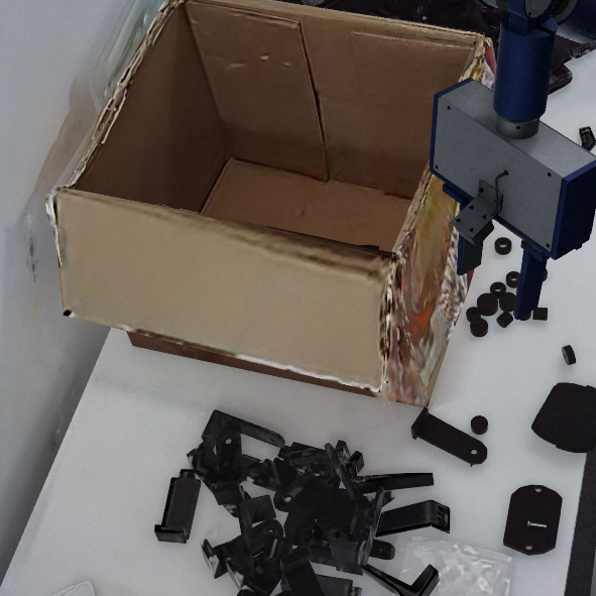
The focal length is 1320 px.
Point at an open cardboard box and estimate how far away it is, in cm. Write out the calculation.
Position in the image: (300, 129)
Edges: (231, 367), (308, 6)
Size in the image = sqrt((308 - 231)^2 + (367 - 6)^2) = 369 px
Actual size ≈ 42.4 cm
Distance = focal length * actual size / size in the image = 1320 * 42.4 / 369 = 151.7 cm
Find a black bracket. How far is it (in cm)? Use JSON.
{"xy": [250, 510], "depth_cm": 144.1}
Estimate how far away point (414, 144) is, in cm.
162.0
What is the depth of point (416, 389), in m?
1.496
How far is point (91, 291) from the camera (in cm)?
141.8
